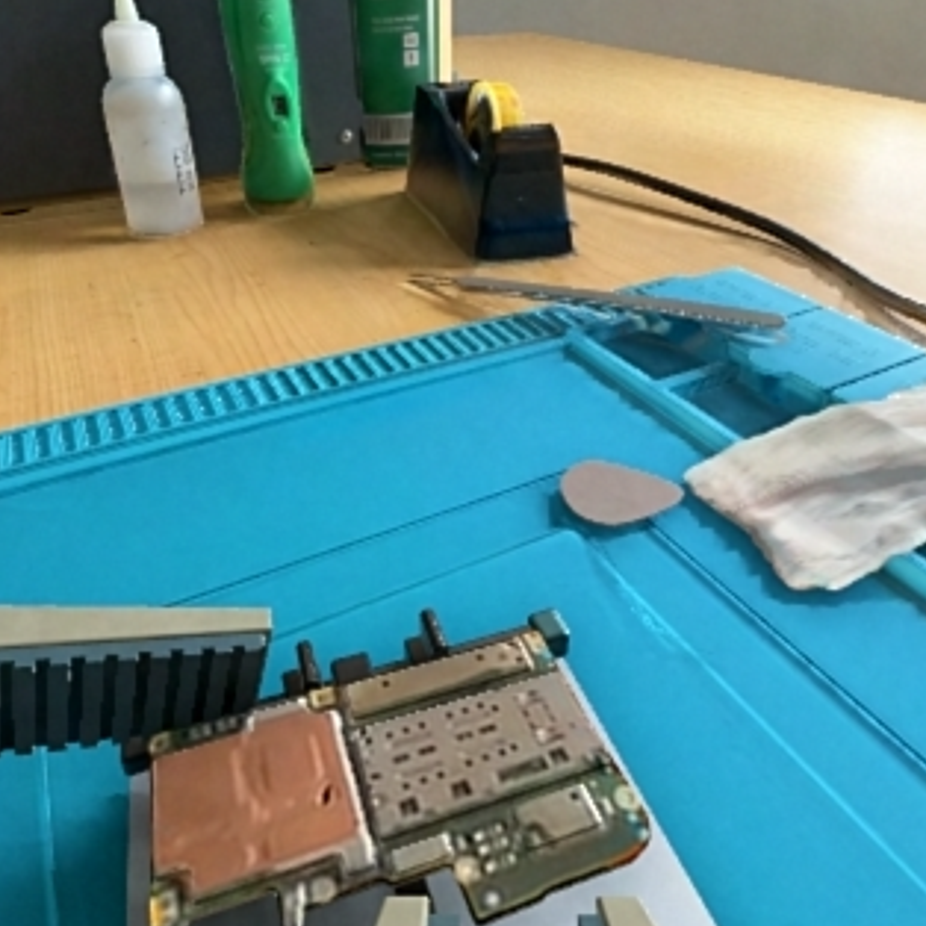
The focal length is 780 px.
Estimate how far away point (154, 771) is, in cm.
11.0
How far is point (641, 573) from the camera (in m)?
0.18
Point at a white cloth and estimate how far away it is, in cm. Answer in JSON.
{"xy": [809, 523], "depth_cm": 18.7}
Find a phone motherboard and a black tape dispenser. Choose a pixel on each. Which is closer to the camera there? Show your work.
Phone motherboard: at (322, 782), depth ~ 10.9 cm
Black tape dispenser: at (529, 193), depth ~ 34.7 cm
Depths: 10.9 < 34.7
Answer: phone motherboard
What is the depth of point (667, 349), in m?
0.28
